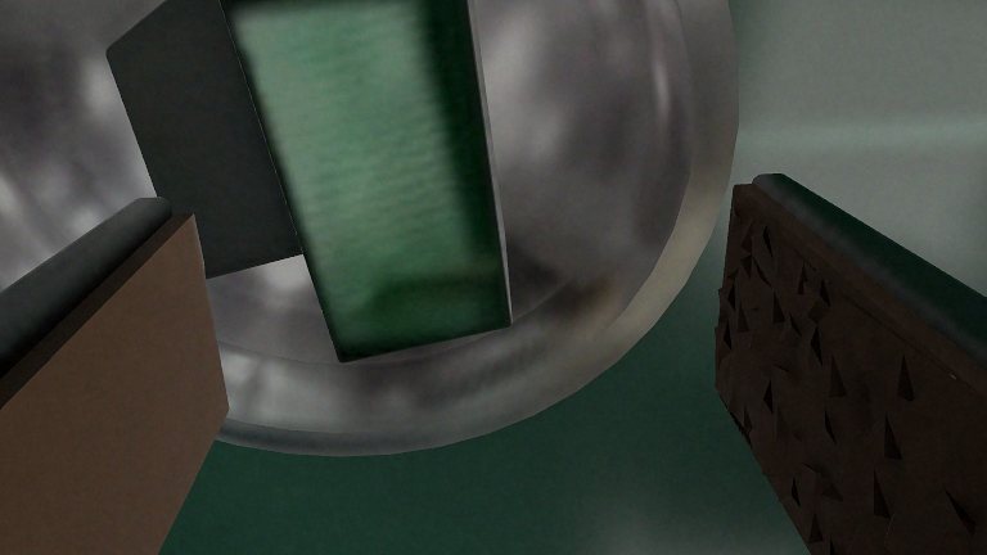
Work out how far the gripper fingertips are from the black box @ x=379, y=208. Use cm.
8.7 cm from the fingertips.
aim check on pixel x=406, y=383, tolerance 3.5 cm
nope
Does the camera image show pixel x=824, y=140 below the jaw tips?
Nope.
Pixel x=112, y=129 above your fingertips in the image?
Yep.
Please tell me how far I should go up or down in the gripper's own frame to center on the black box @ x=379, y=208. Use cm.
Move 1.5 cm down.
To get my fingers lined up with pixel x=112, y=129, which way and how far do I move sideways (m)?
0.090 m left, more or less.
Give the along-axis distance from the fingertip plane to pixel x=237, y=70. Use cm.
Approximately 11.3 cm.
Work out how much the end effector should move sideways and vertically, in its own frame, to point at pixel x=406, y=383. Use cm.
You'd move 1.8 cm left and 8.3 cm down.
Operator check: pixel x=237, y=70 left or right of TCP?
It's left for pixel x=237, y=70.
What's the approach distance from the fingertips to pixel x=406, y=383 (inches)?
It's 4.9 in.
